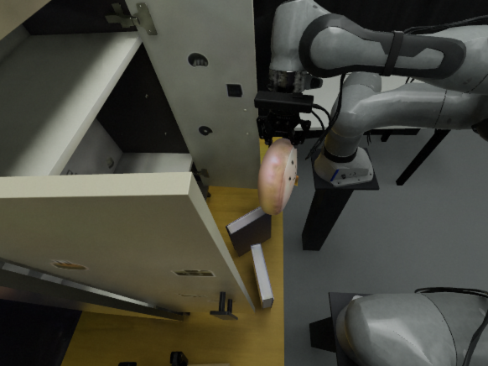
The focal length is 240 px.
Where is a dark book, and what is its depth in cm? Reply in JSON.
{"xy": [246, 226], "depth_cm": 80.1}
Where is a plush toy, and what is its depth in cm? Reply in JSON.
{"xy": [277, 180], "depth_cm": 58.3}
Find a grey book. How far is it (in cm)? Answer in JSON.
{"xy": [266, 298], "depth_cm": 69.2}
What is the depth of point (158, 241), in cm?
19.7
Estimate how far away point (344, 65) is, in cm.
41.3
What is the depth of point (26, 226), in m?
0.177
